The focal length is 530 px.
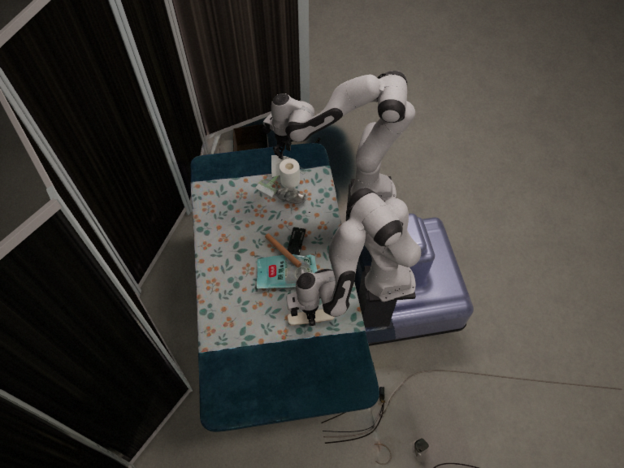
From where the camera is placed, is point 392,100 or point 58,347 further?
point 392,100

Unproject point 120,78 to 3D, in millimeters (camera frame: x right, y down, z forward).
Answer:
(-855, -695, 2345)

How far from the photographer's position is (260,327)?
2.238m

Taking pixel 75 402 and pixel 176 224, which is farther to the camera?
pixel 176 224

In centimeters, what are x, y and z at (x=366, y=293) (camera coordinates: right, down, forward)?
(23.9, 26.4, 232.3)

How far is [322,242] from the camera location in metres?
2.461

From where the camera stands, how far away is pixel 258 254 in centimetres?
242.7

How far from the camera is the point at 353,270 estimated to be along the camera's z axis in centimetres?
182.7

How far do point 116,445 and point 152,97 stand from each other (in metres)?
1.648

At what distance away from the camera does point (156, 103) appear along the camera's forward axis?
267.1cm

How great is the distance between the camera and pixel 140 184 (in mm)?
2771

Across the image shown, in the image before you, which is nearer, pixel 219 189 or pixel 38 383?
pixel 38 383

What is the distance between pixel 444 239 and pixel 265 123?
1.224 m

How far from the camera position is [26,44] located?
180.5 centimetres

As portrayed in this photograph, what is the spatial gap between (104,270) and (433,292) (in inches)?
65.81

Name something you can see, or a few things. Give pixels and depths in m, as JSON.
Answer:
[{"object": "white toilet paper roll", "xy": [280, 169], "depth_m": 2.542}]

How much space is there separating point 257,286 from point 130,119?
102.0cm

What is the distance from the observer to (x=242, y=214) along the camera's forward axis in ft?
8.350
